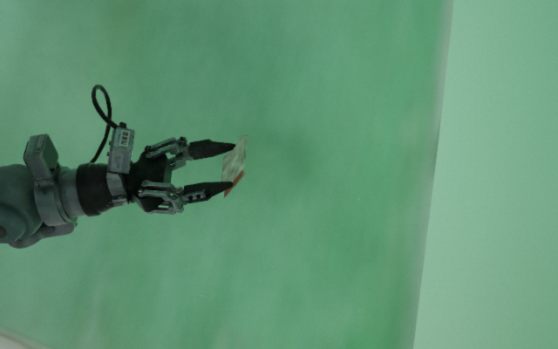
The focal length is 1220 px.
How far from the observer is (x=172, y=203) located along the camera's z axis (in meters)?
1.498

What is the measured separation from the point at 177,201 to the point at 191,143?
0.100 meters

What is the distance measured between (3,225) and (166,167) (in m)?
0.218

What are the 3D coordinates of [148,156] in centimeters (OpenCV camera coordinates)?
(-16.5, -2.3, 155.1)

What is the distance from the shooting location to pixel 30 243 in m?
1.599

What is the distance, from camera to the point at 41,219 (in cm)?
157.7

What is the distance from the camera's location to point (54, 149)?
153.7 cm

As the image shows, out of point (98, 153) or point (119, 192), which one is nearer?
point (119, 192)

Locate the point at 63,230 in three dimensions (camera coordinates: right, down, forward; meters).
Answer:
(-0.281, 0.073, 1.594)

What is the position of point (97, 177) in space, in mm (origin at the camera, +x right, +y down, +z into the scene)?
(-228, 4, 1532)

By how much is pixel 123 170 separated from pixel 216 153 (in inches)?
4.94

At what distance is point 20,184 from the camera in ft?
5.086

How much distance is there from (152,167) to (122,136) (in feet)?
0.219

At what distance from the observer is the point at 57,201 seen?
153.6cm

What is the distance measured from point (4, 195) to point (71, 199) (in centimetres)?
8.5

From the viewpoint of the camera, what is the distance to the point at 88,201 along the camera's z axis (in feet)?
5.027

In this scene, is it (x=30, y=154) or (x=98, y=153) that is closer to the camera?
(x=30, y=154)

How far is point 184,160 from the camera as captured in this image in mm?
1570

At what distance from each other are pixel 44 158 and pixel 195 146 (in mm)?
191

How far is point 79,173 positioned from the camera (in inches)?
60.53

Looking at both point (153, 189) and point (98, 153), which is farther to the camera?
point (98, 153)
